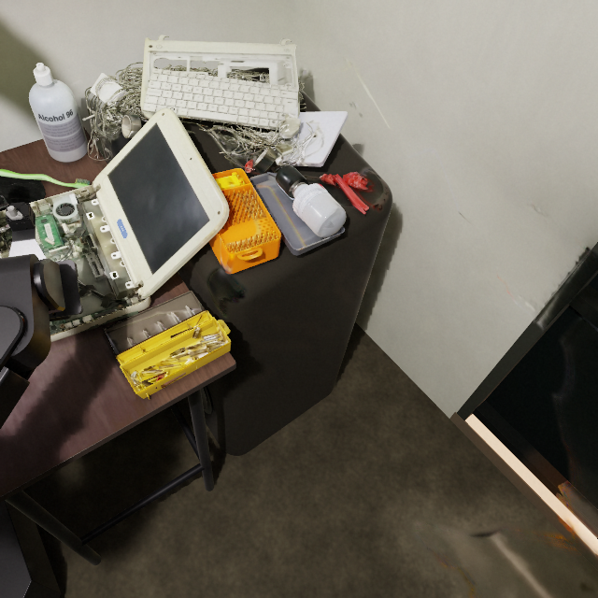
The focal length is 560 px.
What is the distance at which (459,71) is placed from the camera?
0.99 m

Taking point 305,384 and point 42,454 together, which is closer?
point 42,454

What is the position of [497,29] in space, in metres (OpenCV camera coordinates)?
(0.315, -0.427, 0.894)

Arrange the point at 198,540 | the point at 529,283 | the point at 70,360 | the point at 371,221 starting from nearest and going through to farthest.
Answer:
1. the point at 70,360
2. the point at 371,221
3. the point at 529,283
4. the point at 198,540

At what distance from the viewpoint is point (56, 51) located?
3.507 ft

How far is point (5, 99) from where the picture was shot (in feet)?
3.50

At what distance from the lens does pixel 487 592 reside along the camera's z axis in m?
1.36

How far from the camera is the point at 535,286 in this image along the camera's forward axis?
110.2cm

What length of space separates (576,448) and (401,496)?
44.4 centimetres

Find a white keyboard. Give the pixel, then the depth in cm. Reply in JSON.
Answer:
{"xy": [183, 101], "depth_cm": 94.0}

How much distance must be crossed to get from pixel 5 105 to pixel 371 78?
72.2 centimetres

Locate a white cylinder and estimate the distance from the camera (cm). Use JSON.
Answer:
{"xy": [324, 207], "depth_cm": 84.3}

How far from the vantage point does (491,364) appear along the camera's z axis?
4.382ft

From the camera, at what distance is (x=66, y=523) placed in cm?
136.9

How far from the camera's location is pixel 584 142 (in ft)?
2.87

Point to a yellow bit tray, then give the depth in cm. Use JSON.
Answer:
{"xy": [156, 346], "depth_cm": 83.7}

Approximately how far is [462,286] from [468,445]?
0.54m

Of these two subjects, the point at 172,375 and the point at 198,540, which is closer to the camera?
the point at 172,375

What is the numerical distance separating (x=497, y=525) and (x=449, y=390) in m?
0.36

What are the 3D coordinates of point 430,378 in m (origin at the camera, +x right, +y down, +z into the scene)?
(0.368, 0.224, 1.581)
